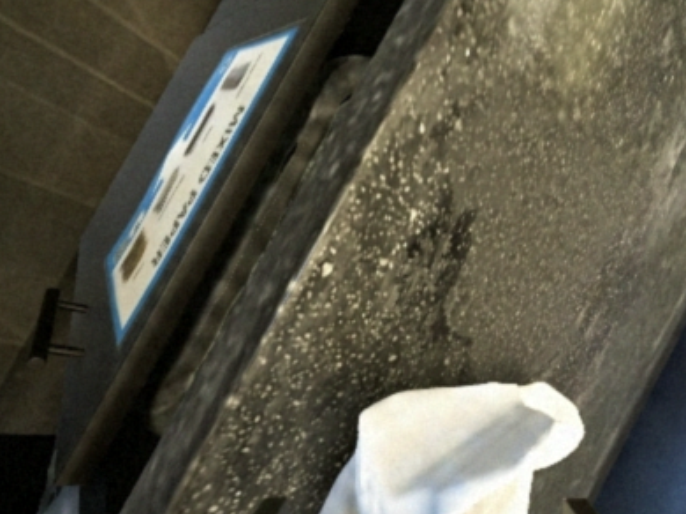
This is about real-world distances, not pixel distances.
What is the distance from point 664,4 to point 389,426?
11.23 inches

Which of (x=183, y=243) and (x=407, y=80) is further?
(x=183, y=243)

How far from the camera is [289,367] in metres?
0.144

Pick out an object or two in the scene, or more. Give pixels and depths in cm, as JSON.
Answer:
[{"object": "cabinet door", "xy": [259, 95], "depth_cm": 30.9}]

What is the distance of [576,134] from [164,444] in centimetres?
24.7

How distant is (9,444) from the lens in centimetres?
91.6

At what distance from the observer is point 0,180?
0.814 m

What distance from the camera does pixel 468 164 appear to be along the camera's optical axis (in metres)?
0.155

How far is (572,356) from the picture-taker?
0.272 meters

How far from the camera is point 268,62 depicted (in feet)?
1.080

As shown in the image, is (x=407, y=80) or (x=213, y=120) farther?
(x=213, y=120)

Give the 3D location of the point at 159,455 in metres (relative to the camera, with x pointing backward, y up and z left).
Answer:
(-0.163, -0.078, 0.067)

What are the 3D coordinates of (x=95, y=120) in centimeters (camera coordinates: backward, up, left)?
(-84.0, 25.5, 43.4)

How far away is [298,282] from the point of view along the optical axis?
0.443ft

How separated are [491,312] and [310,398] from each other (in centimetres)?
11.0

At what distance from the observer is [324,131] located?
0.333 m

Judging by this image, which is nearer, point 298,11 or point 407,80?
point 407,80

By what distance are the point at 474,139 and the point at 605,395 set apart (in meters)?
0.376
